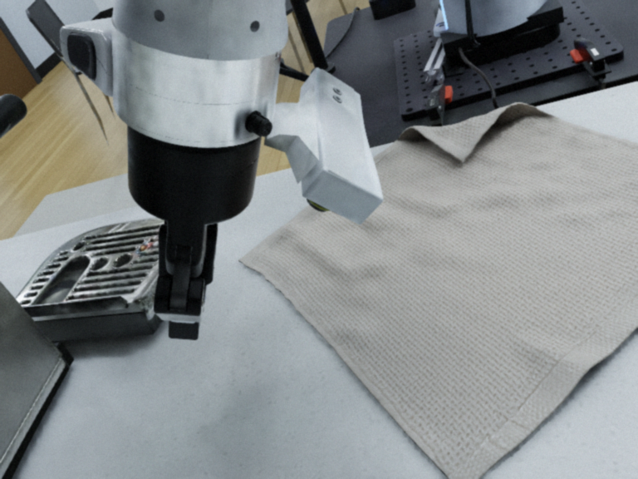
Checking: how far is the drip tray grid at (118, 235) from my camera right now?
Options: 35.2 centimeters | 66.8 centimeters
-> 66.8 centimeters
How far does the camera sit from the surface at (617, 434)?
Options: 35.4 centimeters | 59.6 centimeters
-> 35.4 centimeters
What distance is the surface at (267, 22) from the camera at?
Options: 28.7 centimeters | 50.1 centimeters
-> 28.7 centimeters
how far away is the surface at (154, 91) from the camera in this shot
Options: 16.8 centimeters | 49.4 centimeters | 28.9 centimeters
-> 28.9 centimeters
